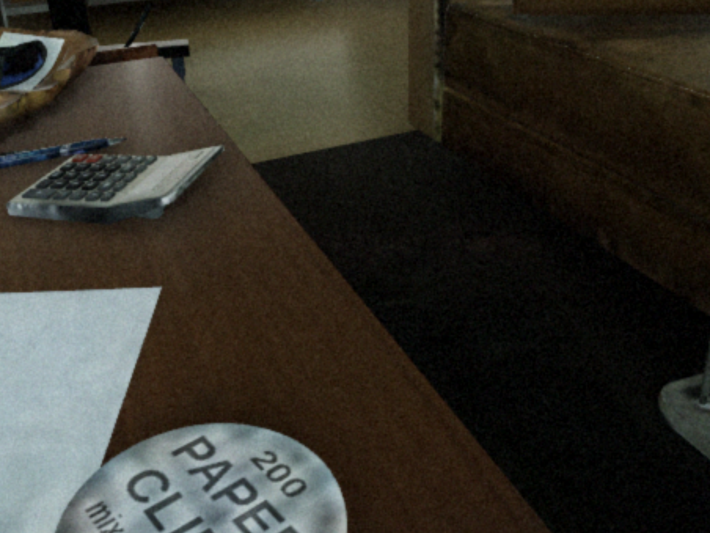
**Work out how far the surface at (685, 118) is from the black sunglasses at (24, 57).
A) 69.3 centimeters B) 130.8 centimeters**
A

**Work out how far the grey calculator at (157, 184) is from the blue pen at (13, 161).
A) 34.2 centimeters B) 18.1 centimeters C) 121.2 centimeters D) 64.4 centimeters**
B

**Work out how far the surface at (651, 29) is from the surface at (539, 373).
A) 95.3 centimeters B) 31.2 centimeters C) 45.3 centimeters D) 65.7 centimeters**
C

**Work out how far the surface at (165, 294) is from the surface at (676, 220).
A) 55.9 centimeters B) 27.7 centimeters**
A

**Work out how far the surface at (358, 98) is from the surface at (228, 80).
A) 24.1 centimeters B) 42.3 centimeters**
B

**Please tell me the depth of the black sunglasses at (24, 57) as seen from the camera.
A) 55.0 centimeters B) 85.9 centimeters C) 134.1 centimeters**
B

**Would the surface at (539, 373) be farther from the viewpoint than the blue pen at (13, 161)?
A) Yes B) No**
A

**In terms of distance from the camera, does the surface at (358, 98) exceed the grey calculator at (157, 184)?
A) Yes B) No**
A

